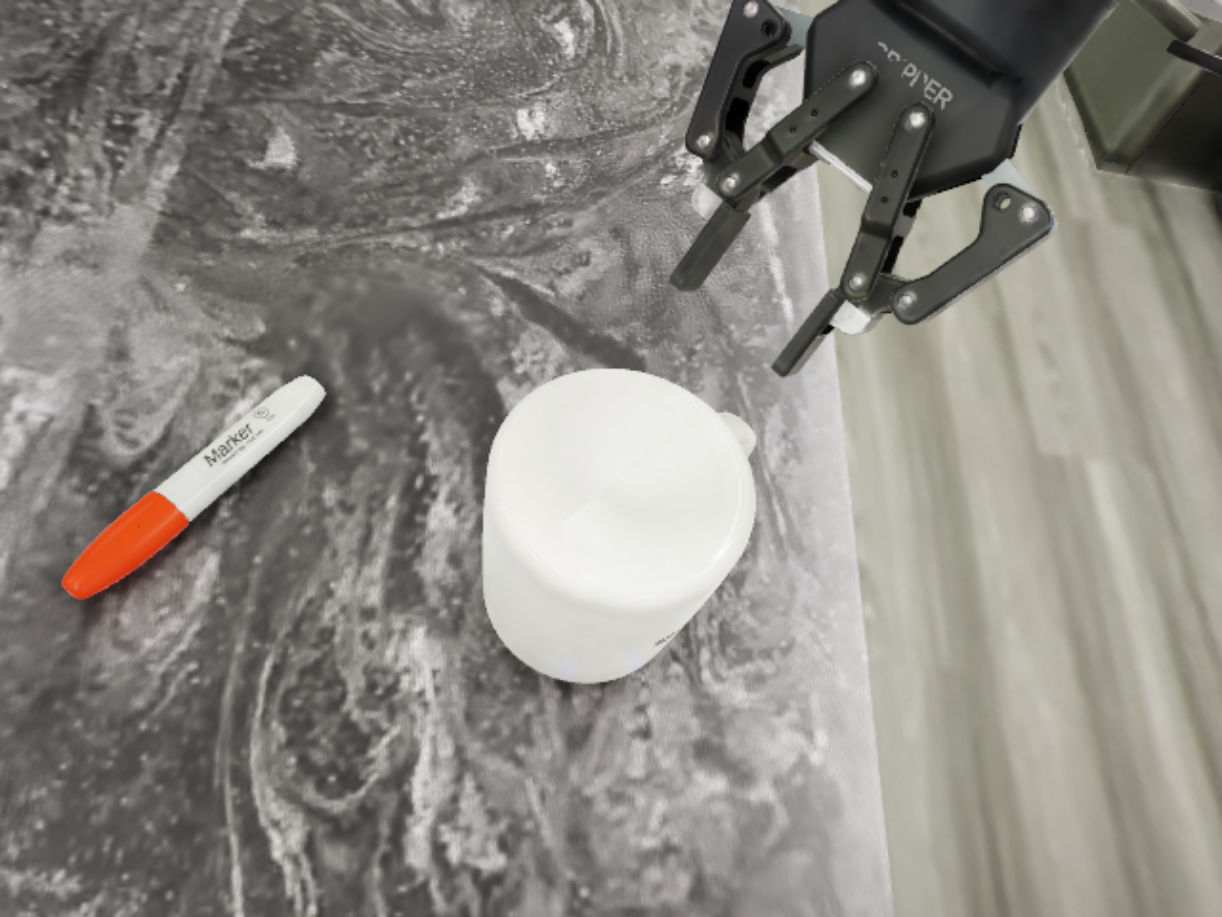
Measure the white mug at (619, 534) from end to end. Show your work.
Physical size ~ 12.8 cm
Edges: (619, 369), (619, 678)
Apparent size = 678 - 369 = 309 px
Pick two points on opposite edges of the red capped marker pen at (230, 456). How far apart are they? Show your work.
Physical size ~ 8.6 cm
Edges: (173, 504), (318, 383)
Apparent size = sqrt((318 - 173)**2 + (504 - 383)**2) = 189 px
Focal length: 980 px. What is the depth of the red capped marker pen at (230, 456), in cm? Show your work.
Distance from the camera = focal length * physical size / apparent size = 980 * 8.6 / 189 = 44.6 cm
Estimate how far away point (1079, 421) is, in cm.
188.4
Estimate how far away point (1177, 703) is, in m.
1.60
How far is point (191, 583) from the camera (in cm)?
41.1
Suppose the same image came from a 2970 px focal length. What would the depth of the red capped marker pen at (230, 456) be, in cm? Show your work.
Distance from the camera = focal length * physical size / apparent size = 2970 * 8.6 / 189 = 135.1 cm
